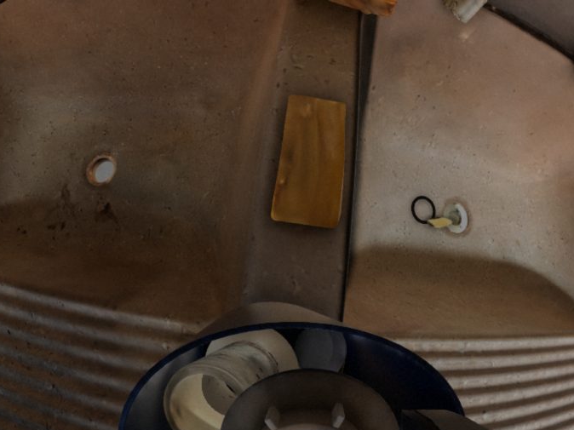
the yellow-brown rectangular block width estimate (millimetres)	44
